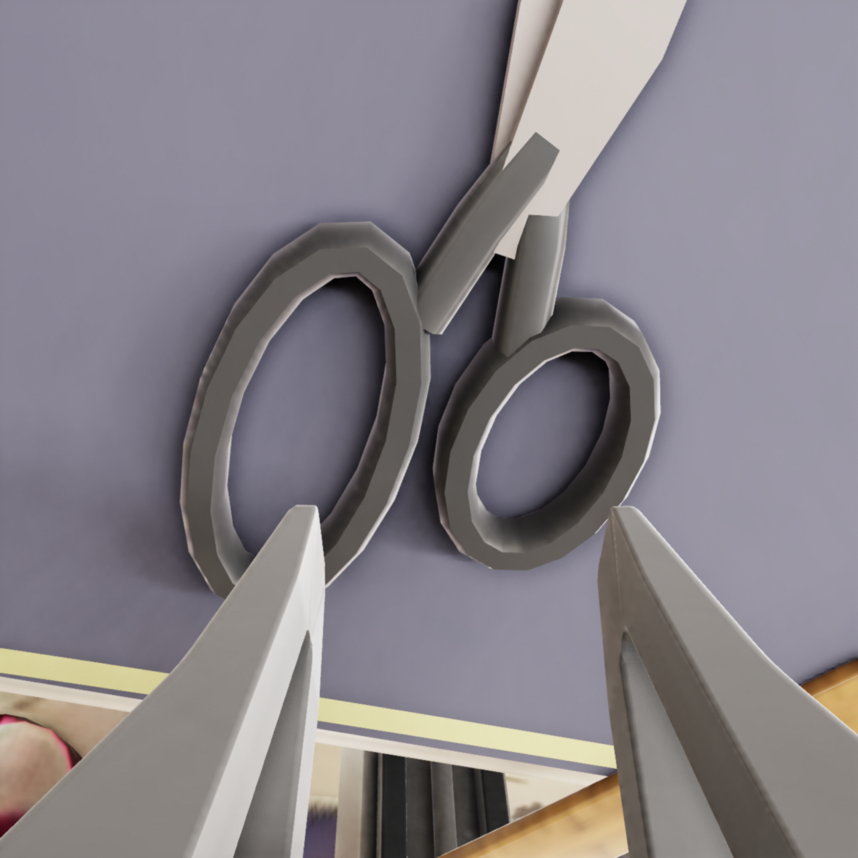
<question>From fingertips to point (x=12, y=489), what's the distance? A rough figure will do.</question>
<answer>Close to 4 inches.</answer>
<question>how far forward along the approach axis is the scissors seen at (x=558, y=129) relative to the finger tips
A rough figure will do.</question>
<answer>Around 2 inches forward.</answer>
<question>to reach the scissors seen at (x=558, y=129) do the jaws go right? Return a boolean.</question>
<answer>true</answer>
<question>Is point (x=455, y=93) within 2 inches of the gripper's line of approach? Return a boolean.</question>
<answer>true</answer>
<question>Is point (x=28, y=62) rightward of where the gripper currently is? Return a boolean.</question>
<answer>false</answer>
